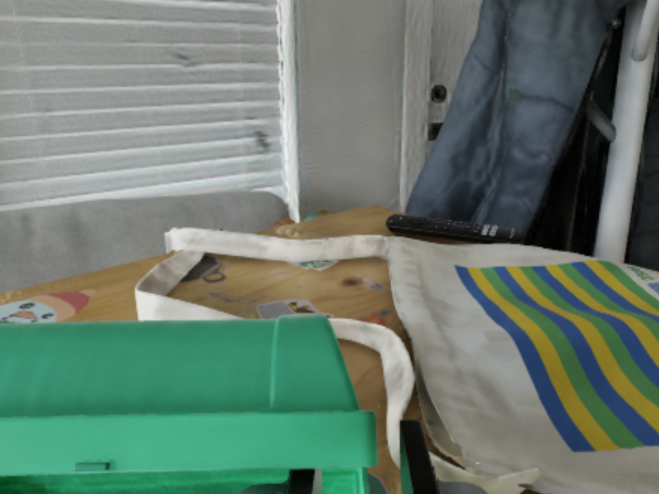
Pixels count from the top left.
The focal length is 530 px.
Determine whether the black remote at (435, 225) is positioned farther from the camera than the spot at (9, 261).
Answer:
No.
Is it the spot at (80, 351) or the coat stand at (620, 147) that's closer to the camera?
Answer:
The spot at (80, 351).
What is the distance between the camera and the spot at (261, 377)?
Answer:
Around 14.1 cm.
